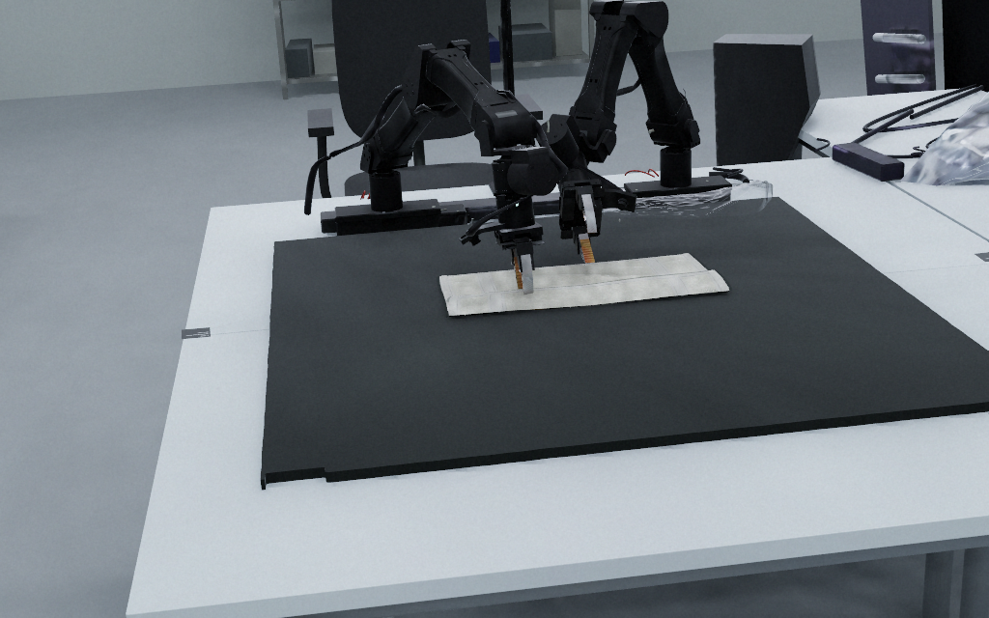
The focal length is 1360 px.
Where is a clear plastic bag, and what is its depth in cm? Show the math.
Location: (727, 202)
Edge pixels: (603, 213), (772, 195)
Span in the image = sqrt((772 - 603)**2 + (213 - 195)**2) = 170 px
Actual span ~ 33.0 cm
Distance from the camera = focal length * actual span / span in the image = 1360 * 33.0 / 170 = 264.0 cm
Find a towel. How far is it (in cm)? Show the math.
Location: (635, 275)
Edge pixels: (441, 297), (718, 272)
Span in the image = sqrt((718 - 441)**2 + (297 - 272)**2) = 278 px
Actual span ~ 45.0 cm
Distance from the camera = focal length * actual span / span in the image = 1360 * 45.0 / 278 = 220.1 cm
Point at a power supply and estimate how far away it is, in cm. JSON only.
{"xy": [867, 165], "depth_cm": 282.5}
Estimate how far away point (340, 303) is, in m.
2.20
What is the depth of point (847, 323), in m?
2.01
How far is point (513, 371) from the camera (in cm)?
189.7
